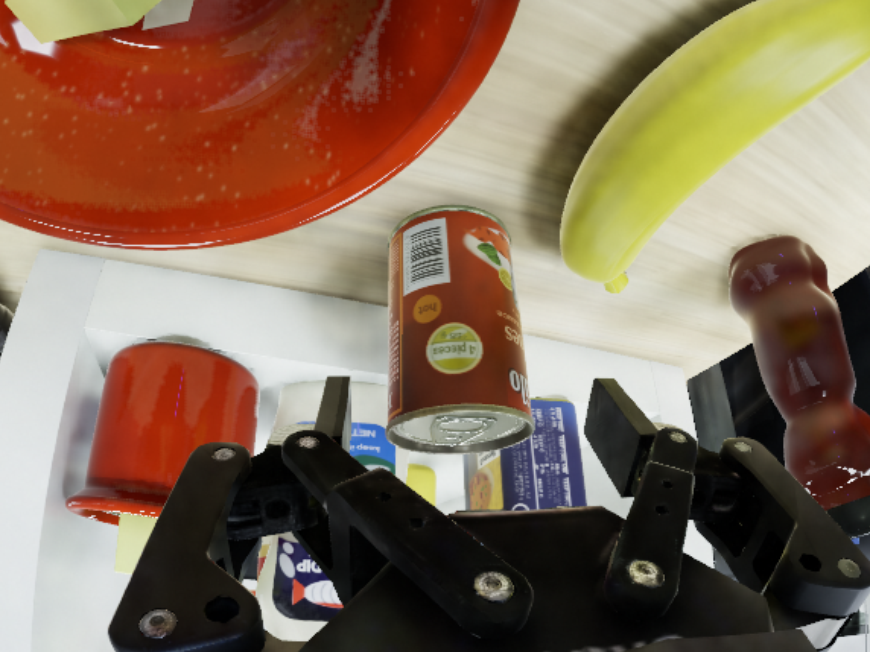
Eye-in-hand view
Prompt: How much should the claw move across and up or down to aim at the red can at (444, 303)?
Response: Left 0.007 m, then up 0.026 m.

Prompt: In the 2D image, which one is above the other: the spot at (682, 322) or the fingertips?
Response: The spot at (682, 322).

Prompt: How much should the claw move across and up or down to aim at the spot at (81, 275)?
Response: Left 0.172 m, then up 0.030 m.

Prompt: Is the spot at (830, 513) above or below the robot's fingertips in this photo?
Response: Below.

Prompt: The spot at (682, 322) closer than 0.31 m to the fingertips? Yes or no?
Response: Yes.

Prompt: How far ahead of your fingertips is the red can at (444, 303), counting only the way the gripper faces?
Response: 0.016 m.

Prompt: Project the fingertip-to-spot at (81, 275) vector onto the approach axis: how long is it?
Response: 0.059 m.

